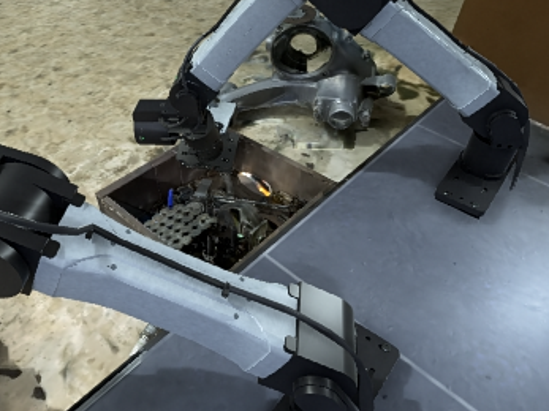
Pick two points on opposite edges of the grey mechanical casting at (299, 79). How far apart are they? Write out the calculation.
Real size ≈ 25.2 cm
Endpoints: (265, 49), (349, 124)
Size in the image = √((349 - 265)² + (124 - 49)²) = 113 px
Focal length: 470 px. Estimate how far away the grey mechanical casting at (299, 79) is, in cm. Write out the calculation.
Depth = focal length · real size / size in the image = 470 · 25.2 / 113 = 104.8 cm
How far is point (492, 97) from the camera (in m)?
0.60
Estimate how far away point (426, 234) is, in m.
0.64
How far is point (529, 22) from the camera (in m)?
0.76
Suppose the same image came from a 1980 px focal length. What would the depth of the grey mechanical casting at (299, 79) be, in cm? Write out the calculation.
Depth = focal length · real size / size in the image = 1980 · 25.2 / 113 = 441.6 cm
